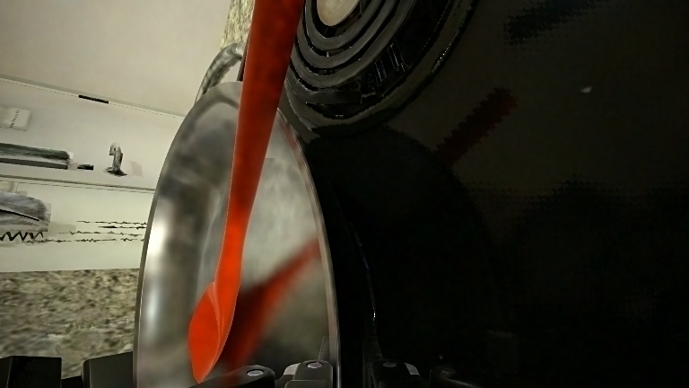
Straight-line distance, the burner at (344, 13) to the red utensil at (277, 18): 99 millimetres.
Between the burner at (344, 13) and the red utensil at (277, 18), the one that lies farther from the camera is the burner.
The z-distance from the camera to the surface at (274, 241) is 245 millimetres.
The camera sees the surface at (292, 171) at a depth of 236 millimetres.
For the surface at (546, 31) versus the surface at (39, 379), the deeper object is the surface at (39, 379).
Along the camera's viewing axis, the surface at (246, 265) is 272 millimetres out.
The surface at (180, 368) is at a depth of 331 millimetres.
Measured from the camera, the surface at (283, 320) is 224 millimetres away.
